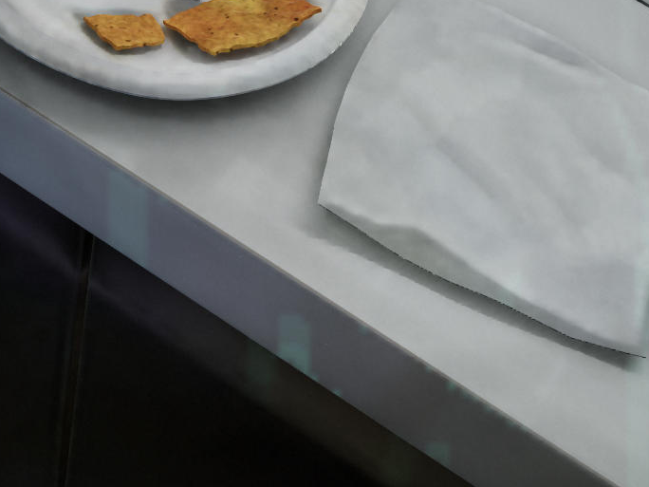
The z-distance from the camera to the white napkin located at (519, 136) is forty-eight centimetres.
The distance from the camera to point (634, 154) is forty-nine centimetres.
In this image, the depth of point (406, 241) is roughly forty-four centimetres.
